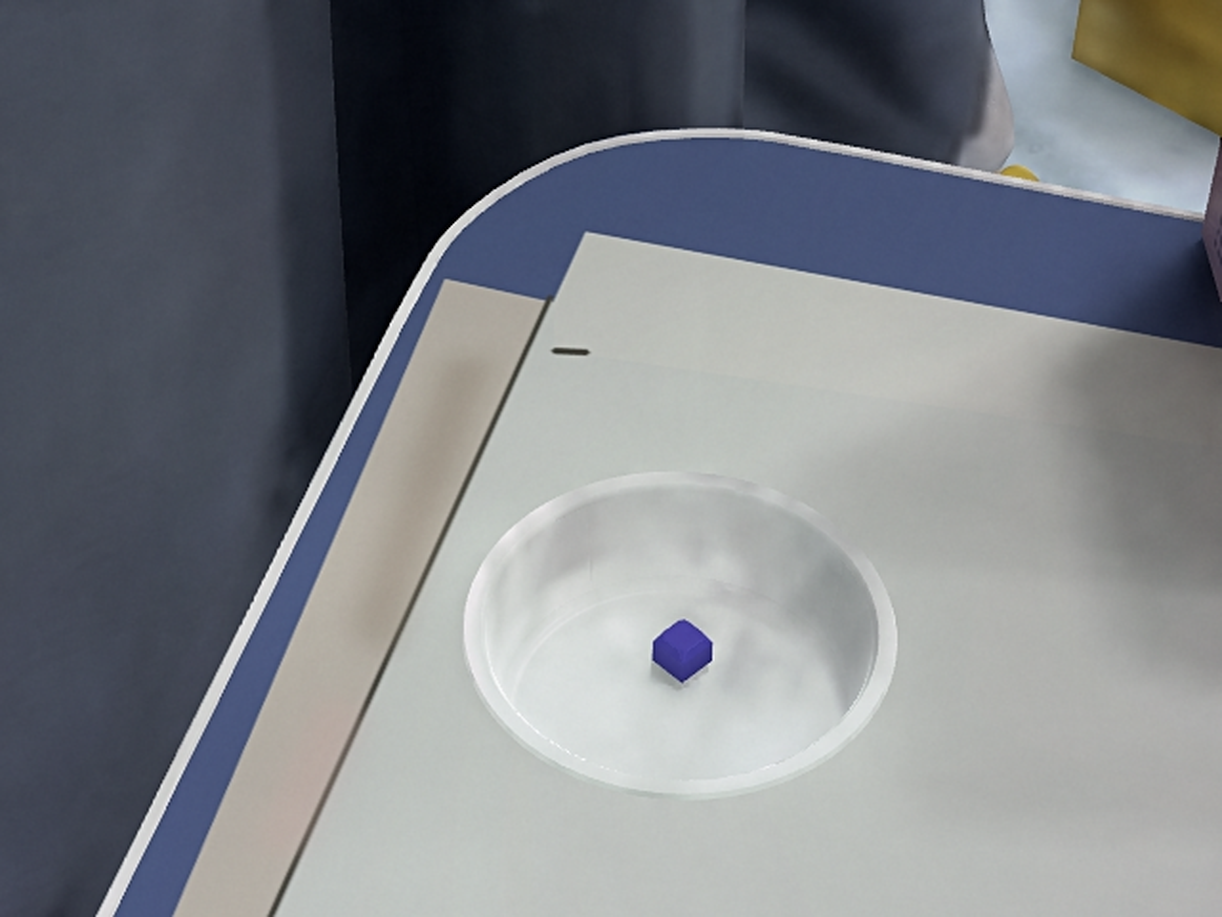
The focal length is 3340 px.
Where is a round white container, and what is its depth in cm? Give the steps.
Position in the image: (755, 707)
Endpoints: (462, 636), (896, 636)
Span in pixels = 896 - 462 = 434 px
Physical span ≈ 8.0 cm
Depth = focal length · physical span / span in pixels = 3340 · 8.0 / 434 = 61.6 cm
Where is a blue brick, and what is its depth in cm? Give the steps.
Position in the image: (680, 652)
Endpoints: (662, 631), (700, 669)
Span in pixels = √((700 - 662)² + (669 - 631)²) = 54 px
Physical span ≈ 1.0 cm
Depth = focal length · physical span / span in pixels = 3340 · 1.0 / 54 = 61.9 cm
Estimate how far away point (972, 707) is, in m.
0.601
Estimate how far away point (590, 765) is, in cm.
58.9
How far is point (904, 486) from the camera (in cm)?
64.0
